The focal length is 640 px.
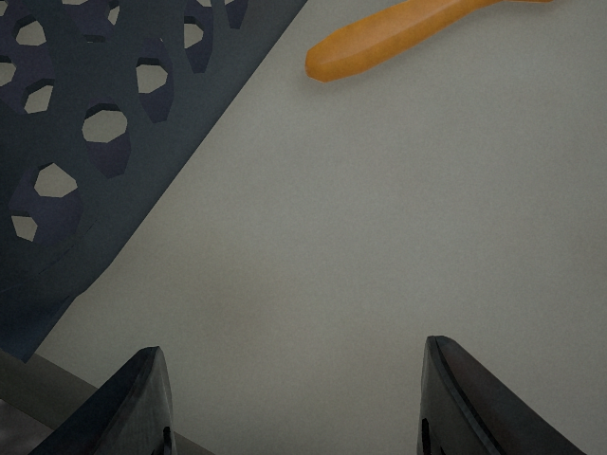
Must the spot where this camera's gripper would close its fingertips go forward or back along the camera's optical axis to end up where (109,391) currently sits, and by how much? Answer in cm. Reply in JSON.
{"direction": "back", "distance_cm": 1.7}

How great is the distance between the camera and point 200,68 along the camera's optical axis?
0.179 meters

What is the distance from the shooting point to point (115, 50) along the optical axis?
0.367 ft

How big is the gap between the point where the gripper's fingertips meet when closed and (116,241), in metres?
0.068

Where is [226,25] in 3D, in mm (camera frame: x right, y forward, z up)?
(-18, 150, 48)

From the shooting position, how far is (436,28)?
18.5 cm

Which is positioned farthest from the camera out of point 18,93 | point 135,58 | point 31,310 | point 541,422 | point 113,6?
point 113,6

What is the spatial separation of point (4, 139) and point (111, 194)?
0.041 m

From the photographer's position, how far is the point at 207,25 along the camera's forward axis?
7.38 inches

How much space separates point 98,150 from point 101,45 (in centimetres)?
6.2

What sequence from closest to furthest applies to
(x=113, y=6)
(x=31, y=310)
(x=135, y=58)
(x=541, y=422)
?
(x=541, y=422)
(x=135, y=58)
(x=31, y=310)
(x=113, y=6)

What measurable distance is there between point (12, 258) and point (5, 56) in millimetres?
89

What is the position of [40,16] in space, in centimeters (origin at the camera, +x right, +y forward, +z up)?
(-3.7, 9.0, 3.0)

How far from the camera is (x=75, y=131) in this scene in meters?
0.112

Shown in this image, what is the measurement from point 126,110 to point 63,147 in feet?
0.060

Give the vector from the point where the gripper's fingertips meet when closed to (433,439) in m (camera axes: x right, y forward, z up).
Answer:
(0.022, -0.003, -0.009)

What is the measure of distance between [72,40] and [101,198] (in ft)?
0.134

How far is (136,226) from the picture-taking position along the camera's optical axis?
0.510 ft

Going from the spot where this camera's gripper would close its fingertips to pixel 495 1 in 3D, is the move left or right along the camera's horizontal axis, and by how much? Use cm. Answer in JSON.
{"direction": "right", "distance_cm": 6.0}

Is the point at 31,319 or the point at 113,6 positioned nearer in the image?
the point at 31,319

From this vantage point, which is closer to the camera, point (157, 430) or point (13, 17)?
point (157, 430)

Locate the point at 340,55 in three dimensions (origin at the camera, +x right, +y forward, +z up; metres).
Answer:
(0.010, 0.174, 0.047)

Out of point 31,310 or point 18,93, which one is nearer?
point 31,310

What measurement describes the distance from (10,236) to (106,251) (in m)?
0.035

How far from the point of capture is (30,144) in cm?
10.2

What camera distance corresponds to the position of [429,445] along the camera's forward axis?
0.092 meters

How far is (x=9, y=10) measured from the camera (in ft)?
0.622
